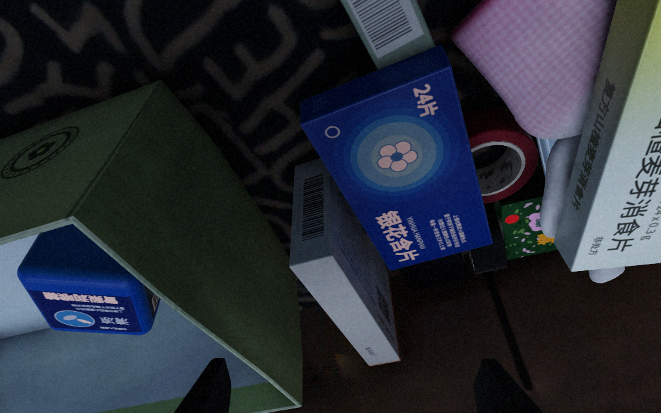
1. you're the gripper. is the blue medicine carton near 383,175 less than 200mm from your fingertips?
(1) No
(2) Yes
2
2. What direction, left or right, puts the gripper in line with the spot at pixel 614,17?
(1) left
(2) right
2
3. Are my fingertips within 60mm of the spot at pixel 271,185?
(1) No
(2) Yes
1
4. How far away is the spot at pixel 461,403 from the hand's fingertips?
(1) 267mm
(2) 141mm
2
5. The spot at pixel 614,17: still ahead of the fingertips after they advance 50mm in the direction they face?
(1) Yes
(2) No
1
